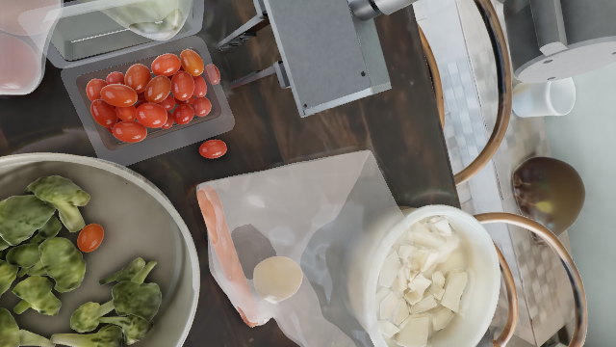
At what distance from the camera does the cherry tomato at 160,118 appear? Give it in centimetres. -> about 36.8 cm
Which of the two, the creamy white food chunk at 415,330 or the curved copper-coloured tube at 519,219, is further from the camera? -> the curved copper-coloured tube
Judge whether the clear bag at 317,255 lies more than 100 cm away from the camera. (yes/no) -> no
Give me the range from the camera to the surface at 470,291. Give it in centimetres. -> about 52.9 cm
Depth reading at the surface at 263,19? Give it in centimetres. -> about 34.5 cm
